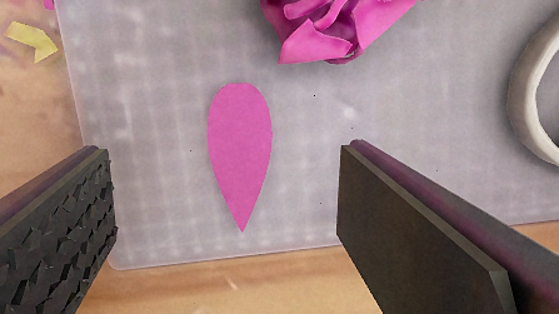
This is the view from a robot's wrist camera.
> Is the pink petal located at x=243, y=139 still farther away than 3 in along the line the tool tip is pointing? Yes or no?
No.
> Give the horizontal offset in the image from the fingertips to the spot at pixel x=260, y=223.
Right 15 mm.
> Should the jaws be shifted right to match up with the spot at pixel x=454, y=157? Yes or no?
Yes.
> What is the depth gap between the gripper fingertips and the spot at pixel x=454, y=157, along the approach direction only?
57 mm.
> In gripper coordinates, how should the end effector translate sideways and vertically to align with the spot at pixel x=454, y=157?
Right 98 mm; down 10 mm.
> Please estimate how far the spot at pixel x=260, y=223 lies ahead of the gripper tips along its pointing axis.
56 mm.
